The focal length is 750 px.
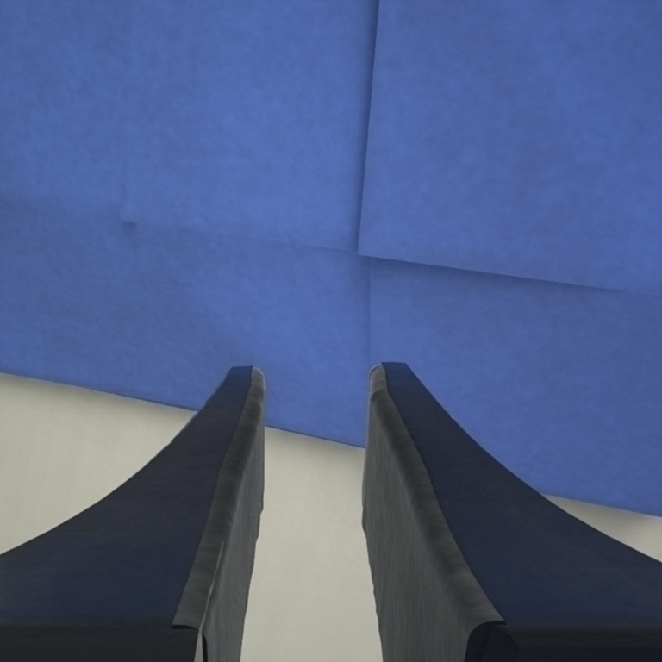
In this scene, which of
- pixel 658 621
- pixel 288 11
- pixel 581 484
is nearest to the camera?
pixel 658 621

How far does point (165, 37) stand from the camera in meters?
0.190

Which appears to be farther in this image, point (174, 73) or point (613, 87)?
point (174, 73)

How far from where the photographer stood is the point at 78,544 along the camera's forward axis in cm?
6.9

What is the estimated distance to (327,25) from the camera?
6.96 inches

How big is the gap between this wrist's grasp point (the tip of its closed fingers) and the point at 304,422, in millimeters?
113

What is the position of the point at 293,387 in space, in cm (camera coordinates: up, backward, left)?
(-1.7, -22.8, 1.1)

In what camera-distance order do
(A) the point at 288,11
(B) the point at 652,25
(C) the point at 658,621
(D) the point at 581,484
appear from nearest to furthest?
(C) the point at 658,621 → (B) the point at 652,25 → (A) the point at 288,11 → (D) the point at 581,484

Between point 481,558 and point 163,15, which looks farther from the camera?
point 163,15

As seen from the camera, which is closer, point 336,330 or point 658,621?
point 658,621

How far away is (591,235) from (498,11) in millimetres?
53

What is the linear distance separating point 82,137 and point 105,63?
0.071 ft

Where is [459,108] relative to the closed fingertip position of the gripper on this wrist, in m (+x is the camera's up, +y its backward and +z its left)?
(0.065, -0.045, -0.031)

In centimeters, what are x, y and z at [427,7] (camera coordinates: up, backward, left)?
(7.1, -16.4, -2.1)

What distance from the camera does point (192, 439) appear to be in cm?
9.3

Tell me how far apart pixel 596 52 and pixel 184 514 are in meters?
0.133

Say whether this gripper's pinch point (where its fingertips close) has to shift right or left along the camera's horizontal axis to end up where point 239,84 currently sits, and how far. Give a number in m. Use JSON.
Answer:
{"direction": "left", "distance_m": 0.021}

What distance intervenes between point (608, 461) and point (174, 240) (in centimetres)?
13.4

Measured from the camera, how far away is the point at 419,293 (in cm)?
19.2

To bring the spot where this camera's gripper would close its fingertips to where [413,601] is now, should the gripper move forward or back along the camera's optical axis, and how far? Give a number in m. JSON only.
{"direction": "back", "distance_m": 0.044}

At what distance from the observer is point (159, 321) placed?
231 millimetres

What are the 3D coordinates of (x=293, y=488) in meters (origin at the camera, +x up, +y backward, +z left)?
(-0.054, -0.256, 0.013)

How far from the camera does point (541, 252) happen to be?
0.570 feet

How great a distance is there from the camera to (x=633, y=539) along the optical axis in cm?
22.9

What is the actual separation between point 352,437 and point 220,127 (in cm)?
10.1

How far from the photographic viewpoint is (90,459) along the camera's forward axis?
277mm
